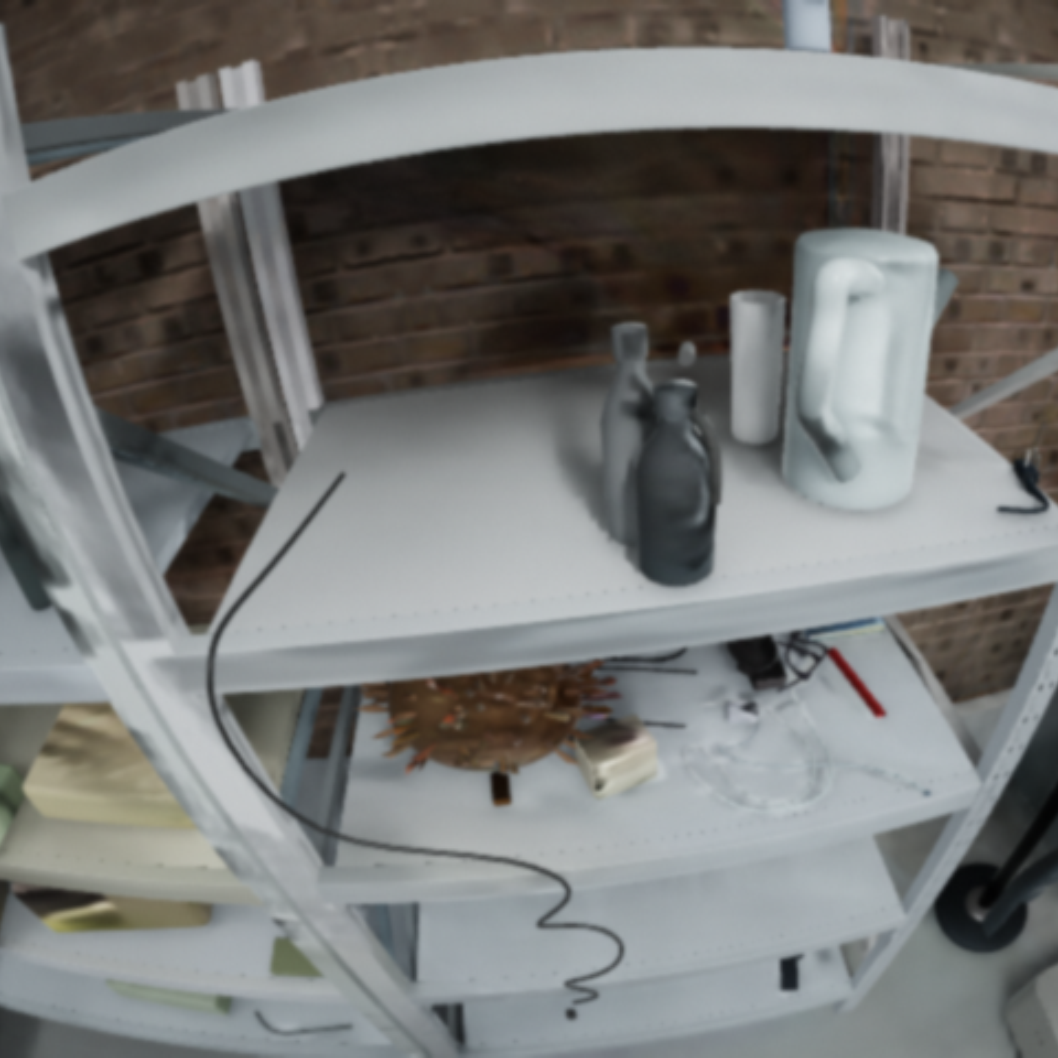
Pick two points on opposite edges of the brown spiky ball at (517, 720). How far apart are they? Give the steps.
True size ≈ 32.0 cm
Endpoints: (376, 735), (612, 711)
Size in the image = √((612 − 376)² + (735 − 711)²) = 237 px
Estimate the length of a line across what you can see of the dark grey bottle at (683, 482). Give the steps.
True size ≈ 7.1 cm
Endpoints: (635, 482), (722, 482)
Size in the image = 722 − 635 = 87 px
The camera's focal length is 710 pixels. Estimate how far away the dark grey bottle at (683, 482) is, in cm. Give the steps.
Distance from the camera = focal length × true size / size in the image = 710 × 7.1 / 87 = 57.9 cm
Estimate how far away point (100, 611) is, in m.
0.55
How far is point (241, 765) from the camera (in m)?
0.64
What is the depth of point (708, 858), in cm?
82.7
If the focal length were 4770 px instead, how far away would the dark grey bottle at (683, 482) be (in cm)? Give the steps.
Distance from the camera = focal length × true size / size in the image = 4770 × 7.1 / 87 = 389.3 cm
